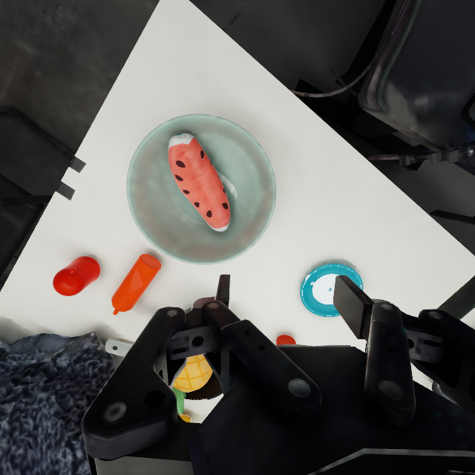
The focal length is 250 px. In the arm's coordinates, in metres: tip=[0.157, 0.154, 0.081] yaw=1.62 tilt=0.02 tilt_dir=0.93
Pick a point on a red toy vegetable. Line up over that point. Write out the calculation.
Red toy vegetable: pixel (76, 274)
Spot straight below the gripper: (260, 233)
Offset right in the image ~ -0.249 m
Offset up in the image ~ -0.072 m
Image right, in the arm's axes = (cos(yaw), sin(yaw)) = (cos(1.62), sin(1.62)) = (-0.049, 0.999)
Image up, in the arm's axes = (-sin(yaw), cos(yaw)) = (-0.999, -0.049)
Move = offset right * image right + offset up * image up = -0.249 * (-0.049, 0.999) + (-0.072) * (-0.999, -0.049) = (0.084, -0.245) m
Goal = tip + move = (0.157, 0.154) + (0.084, -0.245) = (0.241, -0.091) m
Distance to move = sqrt(0.084**2 + (-0.245)**2) = 0.259 m
Lined up to begin with (within 0.02 m)? 0.259 >= 0.02, so no
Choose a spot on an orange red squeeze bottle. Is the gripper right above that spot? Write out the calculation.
Orange red squeeze bottle: pixel (125, 292)
Spot straight below the gripper: (260, 233)
Offset right in the image ~ -0.192 m
Offset up in the image ~ -0.108 m
Image right, in the arm's axes = (cos(yaw), sin(yaw)) = (cos(1.62), sin(1.62)) = (-0.049, 0.999)
Image up, in the arm's axes = (-sin(yaw), cos(yaw)) = (-0.999, -0.049)
Move = offset right * image right + offset up * image up = -0.192 * (-0.049, 0.999) + (-0.108) * (-0.999, -0.049) = (0.117, -0.187) m
Goal = tip + move = (0.157, 0.154) + (0.117, -0.187) = (0.274, -0.033) m
Distance to move = sqrt(0.117**2 + (-0.187)**2) = 0.221 m
Lined up (within 0.02 m)? 0.221 >= 0.02, so no
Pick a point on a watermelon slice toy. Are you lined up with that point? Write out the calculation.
Watermelon slice toy: pixel (203, 177)
Spot straight below the gripper: (260, 233)
Offset right in the image ~ -0.068 m
Offset up in the image ~ 0.062 m
Image right, in the arm's axes = (cos(yaw), sin(yaw)) = (cos(1.62), sin(1.62)) = (-0.049, 0.999)
Image up, in the arm's axes = (-sin(yaw), cos(yaw)) = (-0.999, -0.049)
Move = offset right * image right + offset up * image up = -0.068 * (-0.049, 0.999) + 0.062 * (-0.999, -0.049) = (-0.059, -0.071) m
Goal = tip + move = (0.157, 0.154) + (-0.059, -0.071) = (0.098, 0.083) m
Distance to move = sqrt((-0.059)**2 + (-0.071)**2) = 0.092 m
Lined up (within 0.02 m)? 0.092 >= 0.02, so no
